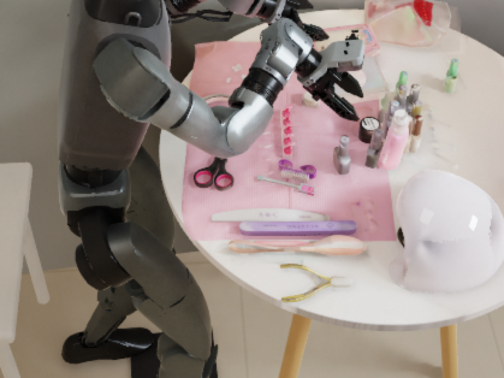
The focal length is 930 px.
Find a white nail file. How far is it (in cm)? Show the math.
Pixel: (288, 214)
Edge pixels: (210, 215), (327, 214)
Apparent size = √((327 - 210)² + (215 - 214)²) = 117 px
Actual size ≈ 18.3 cm
Depth = focal length × actual size / apparent size = 930 × 18.3 / 117 = 145.5 cm
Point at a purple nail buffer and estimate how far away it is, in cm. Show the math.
Pixel: (322, 226)
Edge pixels: (239, 229), (357, 227)
Apparent size = √((357 - 239)² + (229 - 227)²) = 118 px
Actual size ≈ 18.2 cm
Depth = focal length × actual size / apparent size = 930 × 18.2 / 118 = 143.4 cm
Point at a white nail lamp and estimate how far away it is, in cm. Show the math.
Pixel: (443, 213)
Edge pixels: (448, 172), (455, 291)
Apparent size = √((455 - 448)² + (291 - 172)²) = 119 px
Actual size ≈ 17.9 cm
Depth = focal length × actual size / apparent size = 930 × 17.9 / 119 = 139.9 cm
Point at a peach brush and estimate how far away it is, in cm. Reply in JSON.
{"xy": [342, 248], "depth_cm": 139.4}
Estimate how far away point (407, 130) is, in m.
1.486
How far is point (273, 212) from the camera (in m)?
1.457
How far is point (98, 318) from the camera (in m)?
2.020
